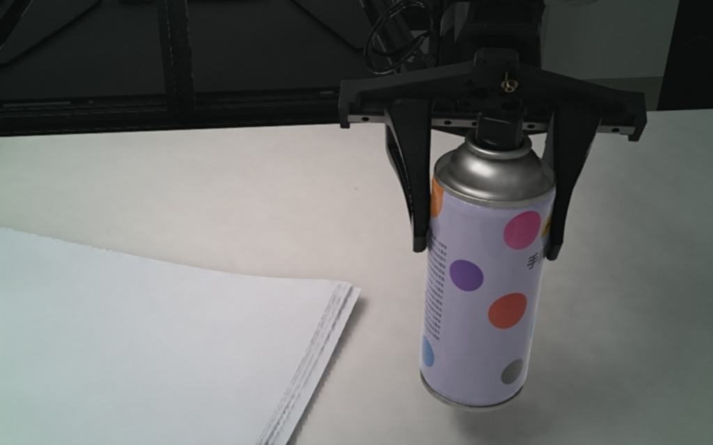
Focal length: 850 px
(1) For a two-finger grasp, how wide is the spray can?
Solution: 5.8 centimeters
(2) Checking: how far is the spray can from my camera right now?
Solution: 40.0 centimeters
